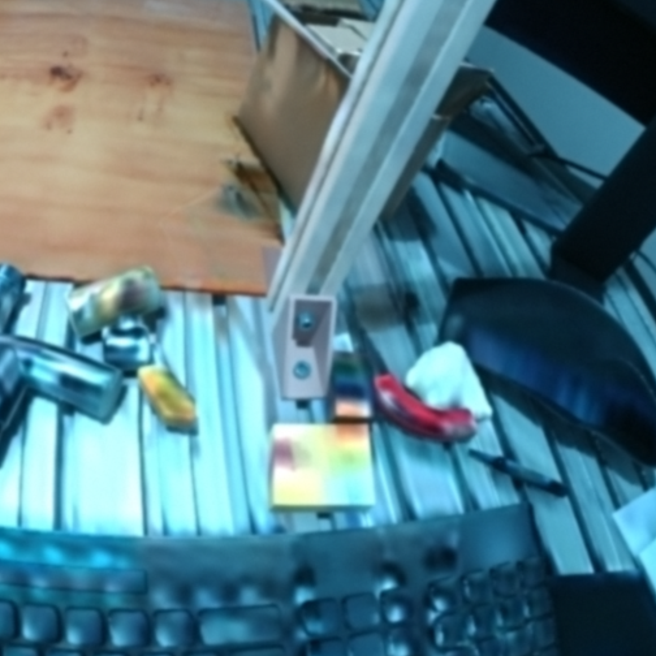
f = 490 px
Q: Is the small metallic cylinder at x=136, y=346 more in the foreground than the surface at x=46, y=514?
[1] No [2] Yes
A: 1
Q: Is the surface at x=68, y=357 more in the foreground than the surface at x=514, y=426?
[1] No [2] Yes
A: 2
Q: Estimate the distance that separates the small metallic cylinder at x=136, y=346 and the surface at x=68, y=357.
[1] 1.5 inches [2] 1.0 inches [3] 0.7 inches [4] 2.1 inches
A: 1
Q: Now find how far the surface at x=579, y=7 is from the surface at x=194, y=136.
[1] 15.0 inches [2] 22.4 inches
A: 1
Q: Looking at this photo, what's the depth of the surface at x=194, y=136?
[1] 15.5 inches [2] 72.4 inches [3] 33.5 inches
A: 1
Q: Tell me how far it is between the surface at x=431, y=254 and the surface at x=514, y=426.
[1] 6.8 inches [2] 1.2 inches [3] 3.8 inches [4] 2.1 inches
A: 1
